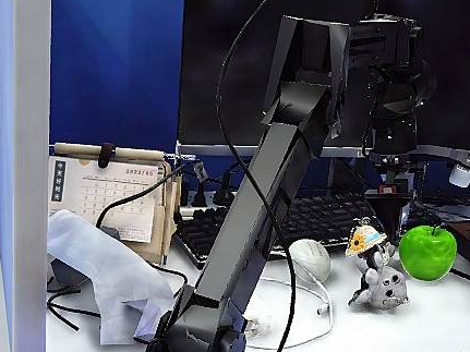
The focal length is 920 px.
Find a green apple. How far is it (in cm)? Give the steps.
Pixel: (419, 252)
Endpoints: (399, 252), (455, 252)
Apparent size = 455 - 399 = 56 px
Physical size: about 8.1 cm
Distance from the camera = focal length * physical size / apparent size = 920 * 8.1 / 56 = 133.1 cm
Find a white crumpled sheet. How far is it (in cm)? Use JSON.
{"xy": [104, 262], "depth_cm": 117.9}
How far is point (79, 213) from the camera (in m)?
1.33
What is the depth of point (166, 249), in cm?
132.1
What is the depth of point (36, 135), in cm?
86.8
